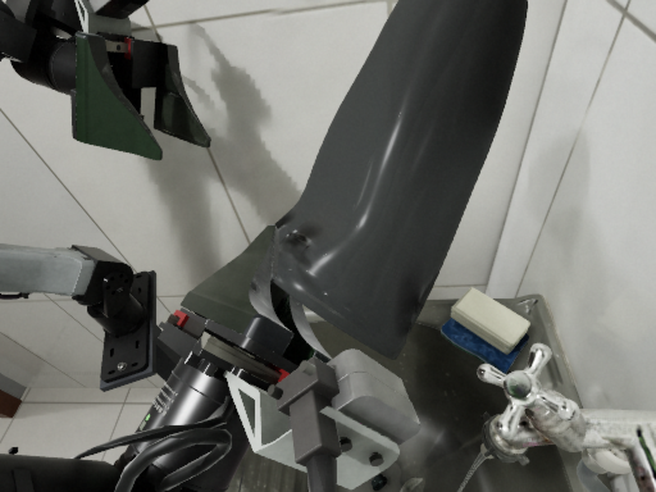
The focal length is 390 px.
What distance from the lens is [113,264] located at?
561 mm

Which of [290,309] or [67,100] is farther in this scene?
[67,100]

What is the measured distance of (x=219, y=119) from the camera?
0.621 metres

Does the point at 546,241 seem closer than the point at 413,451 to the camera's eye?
Yes

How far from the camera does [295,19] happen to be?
19.86 inches

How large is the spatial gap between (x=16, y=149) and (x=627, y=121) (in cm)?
89.1

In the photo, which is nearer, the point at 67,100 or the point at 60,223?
the point at 67,100

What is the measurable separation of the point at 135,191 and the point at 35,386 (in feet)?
4.515

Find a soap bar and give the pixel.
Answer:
[501, 335]

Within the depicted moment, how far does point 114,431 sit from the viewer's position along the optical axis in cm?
145.2

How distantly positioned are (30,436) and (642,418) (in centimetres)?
191.6

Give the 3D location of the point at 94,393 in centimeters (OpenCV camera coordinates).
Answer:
(-93.4, 59.1, 156.3)

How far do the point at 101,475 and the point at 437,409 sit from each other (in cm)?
58.4

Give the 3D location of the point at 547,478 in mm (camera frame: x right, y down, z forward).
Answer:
(268, 284, 477)

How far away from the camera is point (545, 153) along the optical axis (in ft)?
1.826

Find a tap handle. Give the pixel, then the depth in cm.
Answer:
[532,395], 21.7 cm

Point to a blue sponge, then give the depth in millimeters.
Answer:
[455, 333], 557 millimeters

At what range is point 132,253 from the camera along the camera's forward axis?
2.936 feet

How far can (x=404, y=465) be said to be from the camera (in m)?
0.626

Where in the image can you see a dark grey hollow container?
(410, 87)

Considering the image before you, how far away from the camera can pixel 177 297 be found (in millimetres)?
1030
